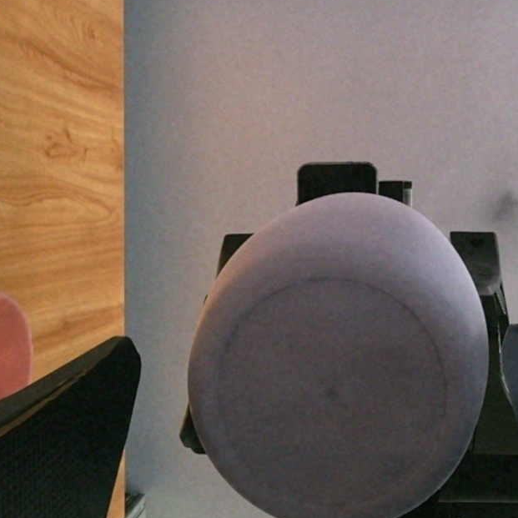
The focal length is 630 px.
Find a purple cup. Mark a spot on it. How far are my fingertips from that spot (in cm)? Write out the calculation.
Where the fingertips would meet: at (317, 325), depth ≈ 14.1 cm
Purple cup: at (329, 341), depth ≈ 11.2 cm
Ahead = object depth − fingertip depth = 11.2 − 14.1 = -2.9 cm
Right of the fingertips ≈ 0.2 cm
Down from the fingertips ≈ -0.1 cm
Straight-line distance = √(ahead² + right² + down²) = √((-2.9)² + 0.2² + (-0.1)²) = 2.9 cm
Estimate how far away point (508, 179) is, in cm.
78.0
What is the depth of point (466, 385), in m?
0.110
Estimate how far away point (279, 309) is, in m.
0.113
